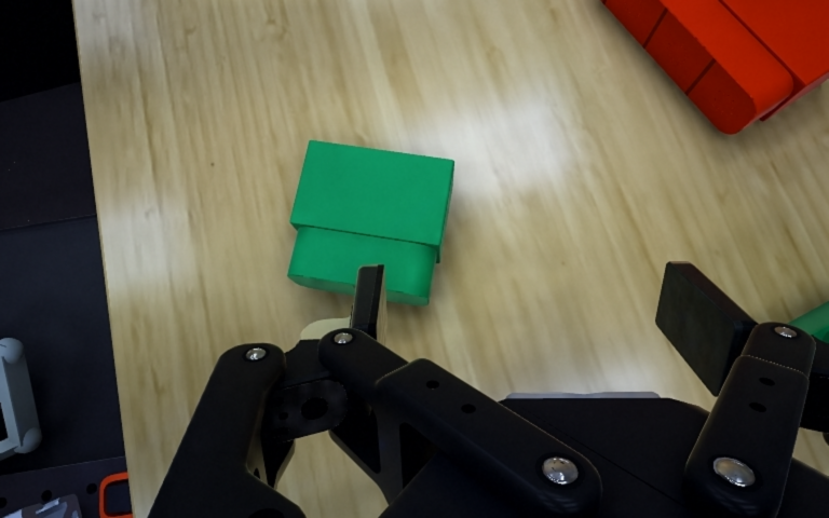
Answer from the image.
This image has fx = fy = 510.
Would the gripper have to move left or right to meet the green block at x=396, y=191?
A. left B. right
A
Robot, how far are your fingertips from the spot at x=98, y=97?
A. 23.6 cm B. 11.4 cm
A
Is the separation between the spot at x=737, y=80 and the tool tip below 18 cm?
A. Yes B. No
A
distance from camera to the green block at x=396, y=191?
A. 21.1 cm B. 53.1 cm C. 33.5 cm
A
How far ahead along the tool axis is the spot at x=345, y=231 from the TCP?
A. 3.9 cm B. 0.9 cm C. 1.8 cm
A
Which direction, up or down in its own view, must the hand go to point right at the green block at x=396, y=191?
A. up B. down
A
What direction, left or right, puts the gripper in line with the spot at x=345, y=231?
A. left B. right
A
